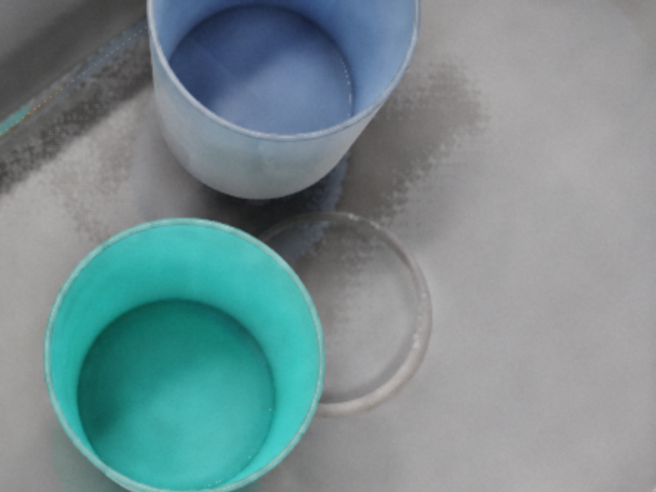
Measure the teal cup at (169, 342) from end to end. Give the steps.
Real size ≈ 5.0 cm
Edges: (84, 257), (284, 457)
Apparent size = sqrt((284 - 84)^2 + (457 - 257)^2) = 283 px
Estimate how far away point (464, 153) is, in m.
0.481
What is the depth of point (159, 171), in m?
0.478
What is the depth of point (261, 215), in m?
0.477
